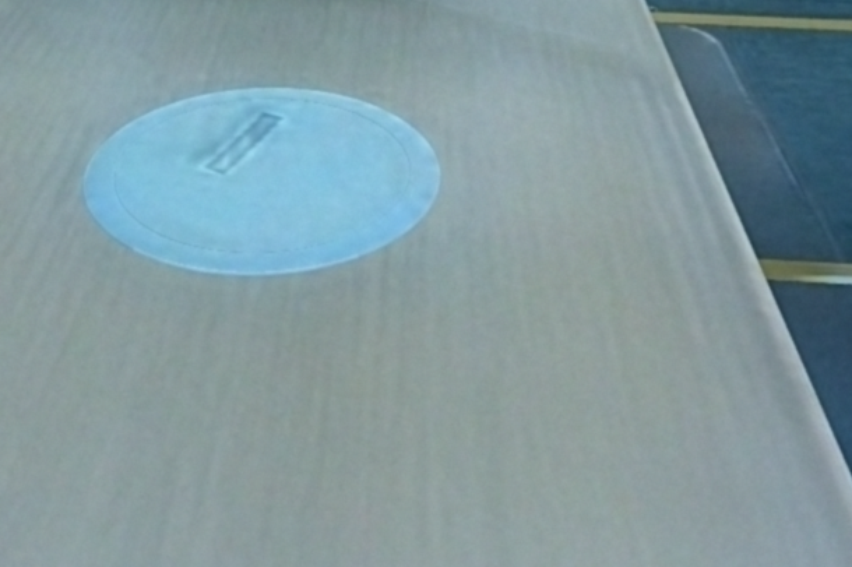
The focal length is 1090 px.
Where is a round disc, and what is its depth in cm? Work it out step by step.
Location: (162, 179)
Edges: (84, 181), (439, 181)
Size in the image = 439 - 84 = 355 px
Real size ≈ 7.2 cm
Depth = focal length × real size / size in the image = 1090 × 7.2 / 355 = 22.1 cm
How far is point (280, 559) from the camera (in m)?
0.147
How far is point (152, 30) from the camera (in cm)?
28.2
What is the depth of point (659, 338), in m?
0.185
